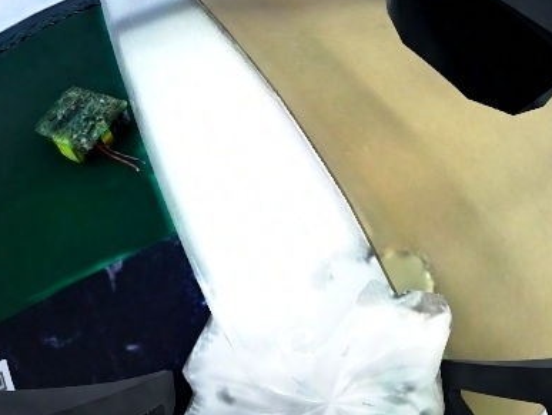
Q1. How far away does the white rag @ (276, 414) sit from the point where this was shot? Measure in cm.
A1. 9.8

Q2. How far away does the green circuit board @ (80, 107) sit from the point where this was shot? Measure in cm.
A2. 15.0

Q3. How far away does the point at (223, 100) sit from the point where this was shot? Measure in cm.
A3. 15.0

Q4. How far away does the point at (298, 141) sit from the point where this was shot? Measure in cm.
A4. 14.2

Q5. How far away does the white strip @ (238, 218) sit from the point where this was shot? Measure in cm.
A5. 12.5

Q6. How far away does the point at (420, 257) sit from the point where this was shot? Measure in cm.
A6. 12.3

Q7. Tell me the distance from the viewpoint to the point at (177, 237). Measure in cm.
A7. 14.0

